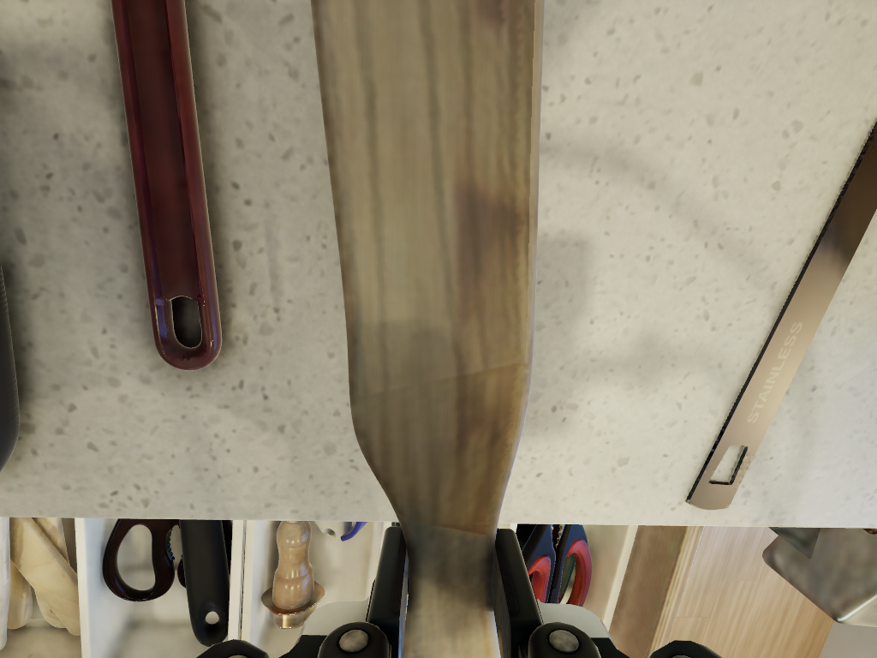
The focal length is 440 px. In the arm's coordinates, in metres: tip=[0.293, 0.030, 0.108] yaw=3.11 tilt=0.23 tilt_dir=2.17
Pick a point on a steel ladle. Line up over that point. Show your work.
Steel ladle: at (755, 419)
Going straight down, the gripper lands at: (427, 458)
Gap right in the image ≈ 0.140 m
Gap up in the image ≈ 0.008 m
Image right, in the arm's axes = (cos(yaw), sin(yaw)) = (cos(3.11), sin(3.11)) = (-1.000, 0.032)
Image up, in the arm's axes = (-sin(yaw), cos(yaw)) = (-0.032, -1.000)
Move = gap right × image right + gap up × image up = 0.140 × (-1.000, 0.032) + 0.008 × (-0.032, -1.000) = (-0.140, -0.004) m
Goal = tip + move = (0.293, 0.030) + (-0.140, -0.004) = (0.153, 0.026) m
Distance to move = √((-0.140)² + (-0.004)²) = 0.140 m
Already lined up (within 0.02 m)? 0.140 ≥ 0.02, so no
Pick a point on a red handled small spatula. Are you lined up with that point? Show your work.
Red handled small spatula: at (163, 142)
Going straight down, the gripper lands at: (427, 458)
Gap right in the image ≈ -0.078 m
Gap up in the image ≈ 0.112 m
Image right, in the arm's axes = (cos(yaw), sin(yaw)) = (cos(3.11), sin(3.11)) = (-1.000, 0.032)
Image up, in the arm's axes = (-sin(yaw), cos(yaw)) = (-0.032, -1.000)
Move = gap right × image right + gap up × image up = -0.078 × (-1.000, 0.032) + 0.112 × (-0.032, -1.000) = (0.074, -0.114) m
Goal = tip + move = (0.293, 0.030) + (0.074, -0.114) = (0.367, -0.084) m
Distance to move = √(0.074² + (-0.114)²) = 0.136 m
Lined up (within 0.02 m)? 0.136 ≥ 0.02, so no
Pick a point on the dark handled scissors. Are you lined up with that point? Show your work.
Dark handled scissors: at (122, 526)
Going straight down, the gripper lands at: (427, 458)
Gap right in the image ≈ -0.192 m
Gap up in the image ≈ -0.111 m
Image right, in the arm's axes = (cos(yaw), sin(yaw)) = (cos(3.11), sin(3.11)) = (-1.000, 0.032)
Image up, in the arm's axes = (-sin(yaw), cos(yaw)) = (-0.032, -1.000)
Move = gap right × image right + gap up × image up = -0.192 × (-1.000, 0.032) + (-0.111) × (-0.032, -1.000) = (0.196, 0.105) m
Goal = tip + move = (0.293, 0.030) + (0.196, 0.105) = (0.489, 0.135) m
Distance to move = √(0.196² + 0.105²) = 0.222 m
Lined up (within 0.02 m)? 0.222 ≥ 0.02, so no
